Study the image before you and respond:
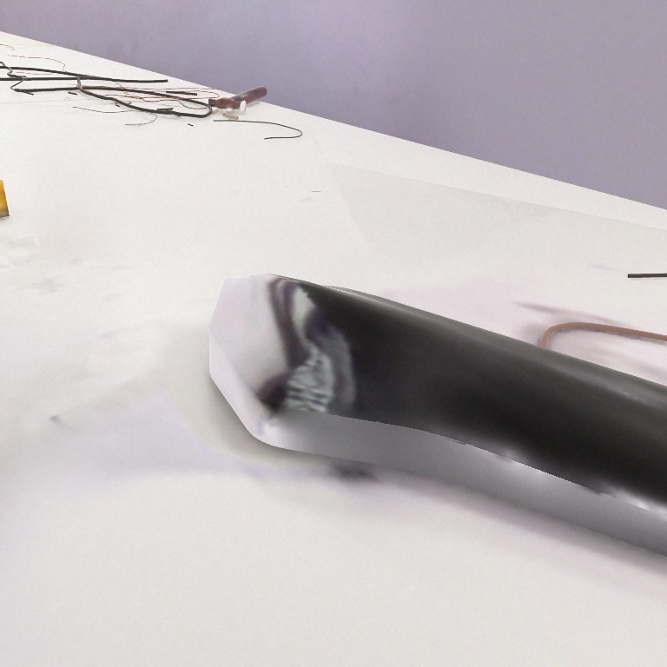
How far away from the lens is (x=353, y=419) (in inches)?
14.57

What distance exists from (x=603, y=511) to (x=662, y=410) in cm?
12.1

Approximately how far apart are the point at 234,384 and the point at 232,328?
49 millimetres

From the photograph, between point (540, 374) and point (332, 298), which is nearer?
point (540, 374)

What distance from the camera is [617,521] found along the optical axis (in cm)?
34.4

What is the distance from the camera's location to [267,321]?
437 mm

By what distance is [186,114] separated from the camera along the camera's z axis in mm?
1304

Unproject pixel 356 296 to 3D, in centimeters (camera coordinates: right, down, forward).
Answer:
(1.9, -3.0, 46.5)

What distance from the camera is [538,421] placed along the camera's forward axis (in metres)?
0.37

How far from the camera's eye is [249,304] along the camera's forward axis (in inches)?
17.80

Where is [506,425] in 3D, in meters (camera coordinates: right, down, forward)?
(0.112, 0.059, 0.371)

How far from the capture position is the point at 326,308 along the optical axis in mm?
435

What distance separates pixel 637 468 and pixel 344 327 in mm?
211

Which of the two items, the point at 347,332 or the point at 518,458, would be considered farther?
the point at 347,332

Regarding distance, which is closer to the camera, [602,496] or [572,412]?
[602,496]

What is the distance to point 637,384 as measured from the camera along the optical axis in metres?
0.46

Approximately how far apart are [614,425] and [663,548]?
78 mm

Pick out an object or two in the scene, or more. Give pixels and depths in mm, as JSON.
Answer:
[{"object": "glossy curved shell", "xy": [600, 476], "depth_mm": 348}, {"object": "reddish-brown hammer", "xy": [221, 103], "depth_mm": 1419}, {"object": "looped black cable", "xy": [61, 72], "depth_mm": 1661}]
